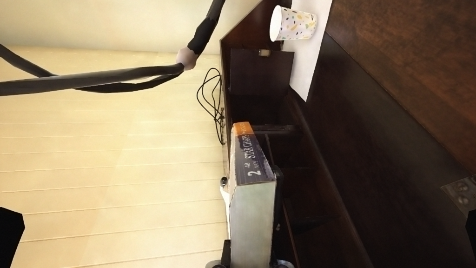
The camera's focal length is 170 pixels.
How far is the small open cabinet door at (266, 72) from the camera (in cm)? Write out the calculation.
Physical span ≈ 22.2 cm
Opposite edges: (230, 71), (290, 73)
Span in pixels = √((290 - 230)² + (73 - 71)²) = 60 px
Depth = focal length × physical span / span in pixels = 170 × 22.2 / 60 = 62.9 cm
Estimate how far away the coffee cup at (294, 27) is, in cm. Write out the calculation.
Physical span ≈ 13.3 cm
Opposite edges: (270, 21), (314, 33)
Span in pixels = √((314 - 270)² + (33 - 21)²) = 46 px
Depth = focal length × physical span / span in pixels = 170 × 13.3 / 46 = 49.2 cm
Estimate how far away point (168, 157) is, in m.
0.753
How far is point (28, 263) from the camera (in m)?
0.496
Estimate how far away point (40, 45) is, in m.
1.192
